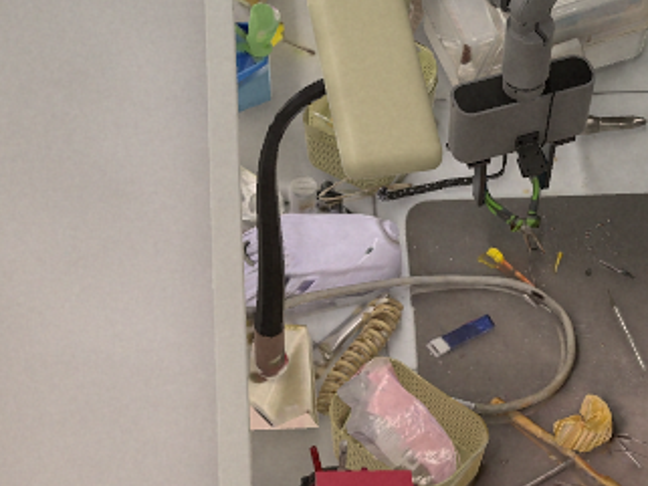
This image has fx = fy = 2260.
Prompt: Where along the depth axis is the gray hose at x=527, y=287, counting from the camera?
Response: 2.6 m.

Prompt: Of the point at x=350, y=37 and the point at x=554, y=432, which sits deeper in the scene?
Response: The point at x=554, y=432.

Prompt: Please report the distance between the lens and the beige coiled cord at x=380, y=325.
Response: 2.5 m.

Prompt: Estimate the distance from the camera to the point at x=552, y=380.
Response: 2.5 m.

